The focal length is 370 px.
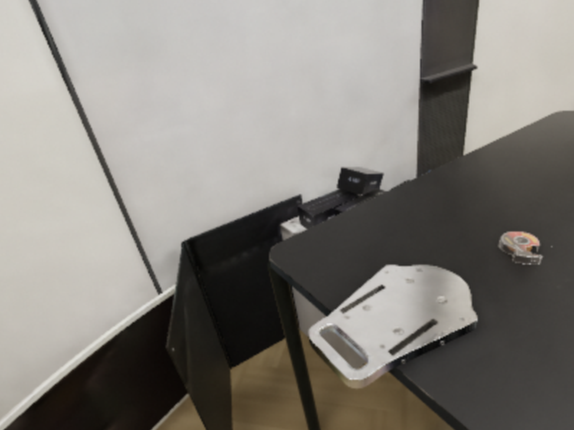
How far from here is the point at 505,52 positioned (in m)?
1.675

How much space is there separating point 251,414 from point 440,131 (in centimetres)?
140.7

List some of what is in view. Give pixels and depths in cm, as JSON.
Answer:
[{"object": "clear tape dispenser", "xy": [511, 243], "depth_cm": 69.2}, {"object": "black box", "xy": [369, 181], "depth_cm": 130.1}, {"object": "silver metal plate", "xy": [373, 318], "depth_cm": 57.8}]

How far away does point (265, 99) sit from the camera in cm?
119.5

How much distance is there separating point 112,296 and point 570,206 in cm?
126.4

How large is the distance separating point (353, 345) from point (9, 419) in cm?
80.5

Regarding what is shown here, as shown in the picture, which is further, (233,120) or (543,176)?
(233,120)

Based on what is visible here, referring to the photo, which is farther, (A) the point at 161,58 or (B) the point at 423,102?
(B) the point at 423,102

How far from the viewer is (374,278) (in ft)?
2.175

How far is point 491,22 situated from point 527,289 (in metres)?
1.413

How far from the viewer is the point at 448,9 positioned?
1.426 meters

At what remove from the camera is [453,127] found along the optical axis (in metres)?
1.681

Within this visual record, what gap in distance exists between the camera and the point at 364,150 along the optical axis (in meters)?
1.468

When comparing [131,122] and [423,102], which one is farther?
[423,102]

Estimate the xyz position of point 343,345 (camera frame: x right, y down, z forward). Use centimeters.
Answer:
(20.9, 47.8, 130.3)

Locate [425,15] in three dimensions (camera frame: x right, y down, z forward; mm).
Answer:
(515, -728, 1383)

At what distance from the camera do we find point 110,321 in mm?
1195

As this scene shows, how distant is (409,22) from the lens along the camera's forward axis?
4.462 feet
